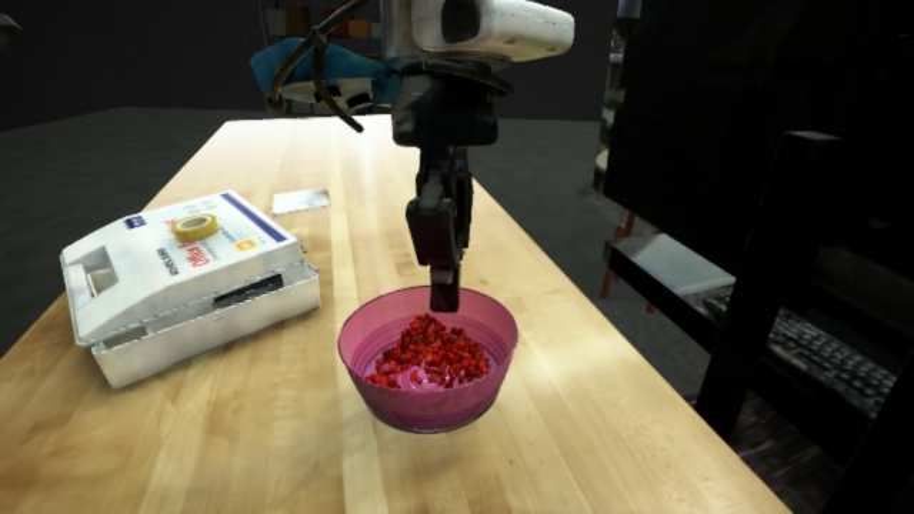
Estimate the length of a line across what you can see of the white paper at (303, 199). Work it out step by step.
True size ≈ 9.8 cm
Endpoints: (272, 205), (329, 195)
Size in the image = √((329 - 272)² + (205 - 195)²) = 58 px
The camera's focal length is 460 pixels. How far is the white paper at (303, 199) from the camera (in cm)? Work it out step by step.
Depth = focal length × true size / size in the image = 460 × 9.8 / 58 = 77.7 cm
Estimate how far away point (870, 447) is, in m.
0.62
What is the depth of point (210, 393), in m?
0.40
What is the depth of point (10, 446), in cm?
34.9
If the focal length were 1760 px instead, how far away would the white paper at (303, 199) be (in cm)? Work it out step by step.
Depth = focal length × true size / size in the image = 1760 × 9.8 / 58 = 297.4 cm
